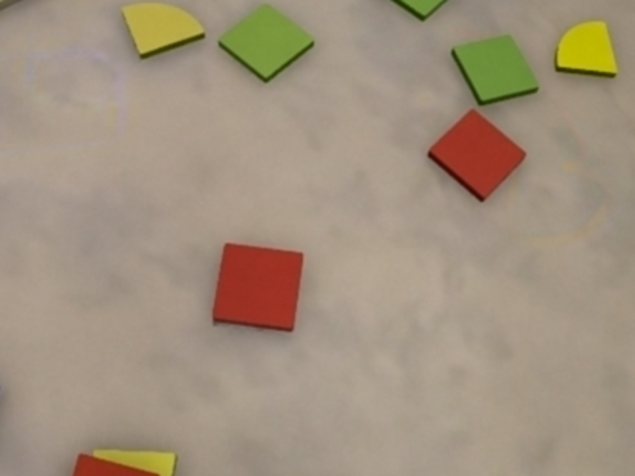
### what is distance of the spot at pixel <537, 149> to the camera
26.8cm

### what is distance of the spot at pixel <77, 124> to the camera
26.2cm

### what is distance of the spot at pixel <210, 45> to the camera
27.8cm

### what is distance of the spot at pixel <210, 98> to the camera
26.8cm

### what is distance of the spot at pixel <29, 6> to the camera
28.4cm

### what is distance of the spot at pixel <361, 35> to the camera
28.3cm

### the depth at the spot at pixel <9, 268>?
24.0cm

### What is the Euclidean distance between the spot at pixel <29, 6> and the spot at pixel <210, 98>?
9.0cm

